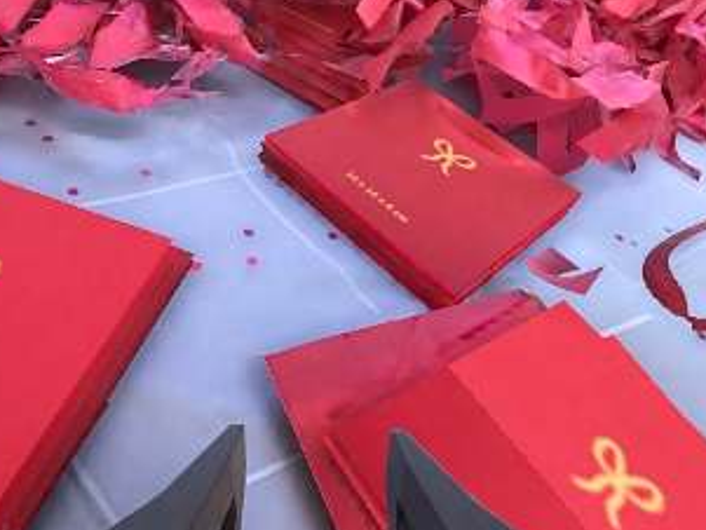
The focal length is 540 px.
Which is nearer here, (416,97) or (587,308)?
(587,308)

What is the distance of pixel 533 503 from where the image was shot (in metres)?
0.19

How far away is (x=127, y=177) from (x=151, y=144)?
0.03m

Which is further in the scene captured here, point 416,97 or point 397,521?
point 416,97

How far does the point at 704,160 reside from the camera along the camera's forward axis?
0.47 meters

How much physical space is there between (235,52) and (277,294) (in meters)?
0.16

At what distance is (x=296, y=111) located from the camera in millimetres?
365

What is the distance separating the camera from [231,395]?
21.5 centimetres

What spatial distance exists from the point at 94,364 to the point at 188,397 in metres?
0.04

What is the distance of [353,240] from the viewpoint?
0.29m

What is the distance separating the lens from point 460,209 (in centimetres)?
30.7

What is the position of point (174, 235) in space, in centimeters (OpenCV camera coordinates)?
(-9.1, -1.4, 26.4)

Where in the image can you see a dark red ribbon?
[667,291]

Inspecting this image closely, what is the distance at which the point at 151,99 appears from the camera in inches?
10.80

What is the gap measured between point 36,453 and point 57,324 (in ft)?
0.16

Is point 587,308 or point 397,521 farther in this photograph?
point 587,308

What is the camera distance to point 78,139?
290 mm

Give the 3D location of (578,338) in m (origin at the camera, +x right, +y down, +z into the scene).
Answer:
(0.099, 0.034, 0.251)
